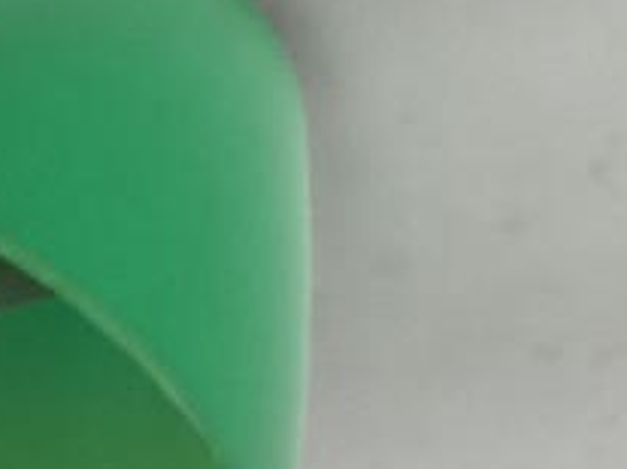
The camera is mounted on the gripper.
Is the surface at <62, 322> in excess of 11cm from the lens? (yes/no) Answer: Yes
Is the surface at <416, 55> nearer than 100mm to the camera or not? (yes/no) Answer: No
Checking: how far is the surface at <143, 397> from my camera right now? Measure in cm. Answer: Around 19.0cm
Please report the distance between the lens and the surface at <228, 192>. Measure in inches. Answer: Around 5.4in
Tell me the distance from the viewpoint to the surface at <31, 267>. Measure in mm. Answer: Around 109mm
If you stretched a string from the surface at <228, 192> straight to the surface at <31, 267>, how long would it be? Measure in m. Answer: Around 0.032m
